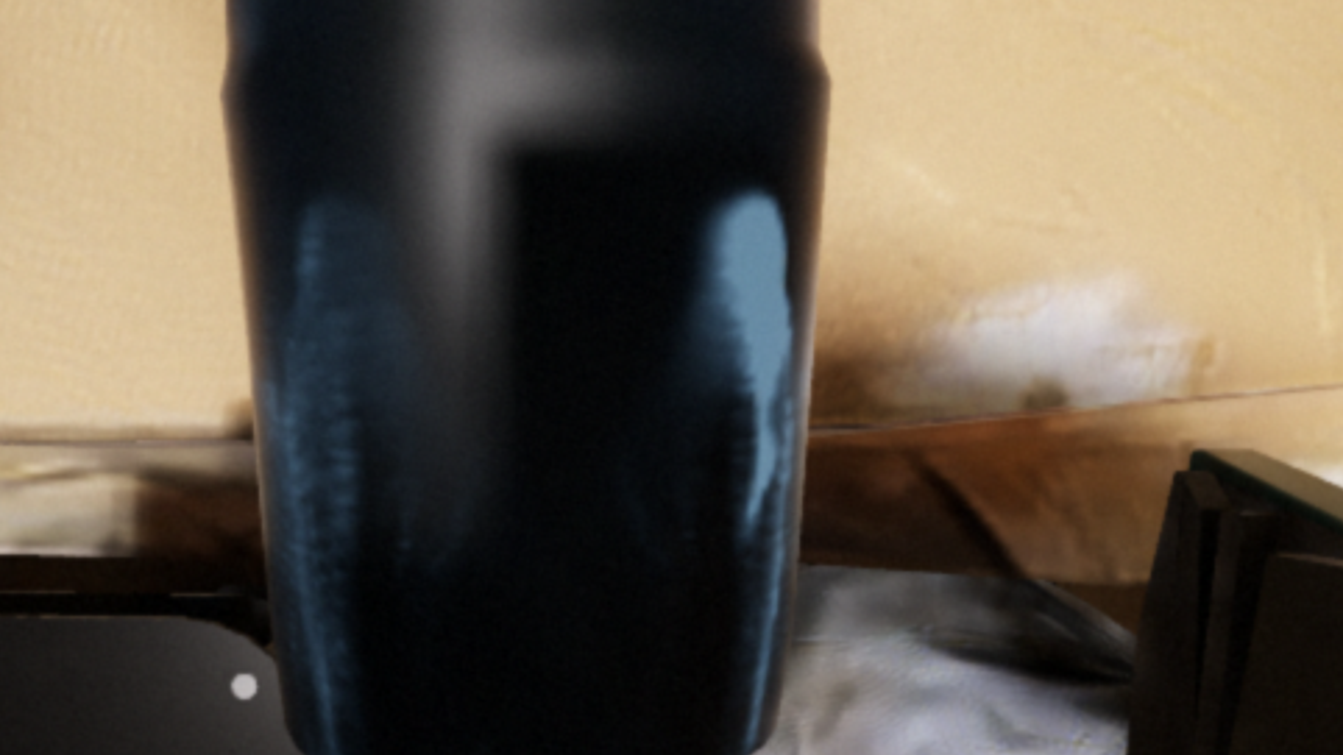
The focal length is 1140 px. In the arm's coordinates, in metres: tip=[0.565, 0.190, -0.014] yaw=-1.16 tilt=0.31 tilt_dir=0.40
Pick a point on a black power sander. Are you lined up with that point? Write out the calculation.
Black power sander: at (569, 385)
Going straight down, the gripper lands at: (539, 585)
Error right in the image ≈ 0.002 m
Error up in the image ≈ 0.018 m
Image right, in the arm's axes = (cos(yaw), sin(yaw)) = (cos(-1.16), sin(-1.16)) = (0.399, -0.917)
Image up, in the arm's axes = (-sin(yaw), cos(yaw)) = (0.917, 0.399)
Move = error right × image right + error up × image up = 0.002 × (0.399, -0.917) + 0.018 × (0.917, 0.399) = (0.017, 0.005) m
New position = tip + move = (0.565, 0.190) + (0.017, 0.005) = (0.582, 0.195) m
Distance to move = √(0.017² + 0.005²) = 0.018 m
Lined up (within 0.02 m)? 0.018 < 0.02, so yes
